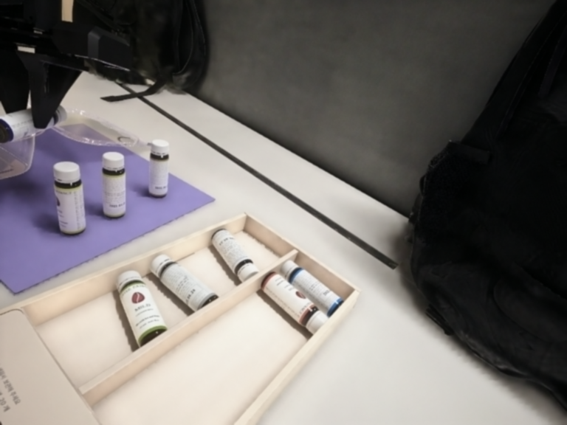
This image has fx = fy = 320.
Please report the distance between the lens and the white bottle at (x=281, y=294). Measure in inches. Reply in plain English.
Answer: The depth of the white bottle at (x=281, y=294) is 12.7 inches.
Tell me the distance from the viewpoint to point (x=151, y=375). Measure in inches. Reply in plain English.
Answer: From where the picture was taken, point (x=151, y=375) is about 9.7 inches away.
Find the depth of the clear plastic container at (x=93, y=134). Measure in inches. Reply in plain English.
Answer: Judging by eye, the clear plastic container at (x=93, y=134) is 20.3 inches from the camera.
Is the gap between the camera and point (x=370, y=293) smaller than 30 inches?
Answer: Yep.
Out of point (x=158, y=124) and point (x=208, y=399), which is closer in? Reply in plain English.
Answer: Looking at point (x=158, y=124) and point (x=208, y=399), what sits nearer the lens is point (x=208, y=399).
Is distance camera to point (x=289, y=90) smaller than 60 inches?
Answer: Yep.
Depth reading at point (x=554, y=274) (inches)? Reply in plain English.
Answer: The camera sees point (x=554, y=274) at a depth of 13.1 inches.
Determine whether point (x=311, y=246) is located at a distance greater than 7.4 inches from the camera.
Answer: Yep.
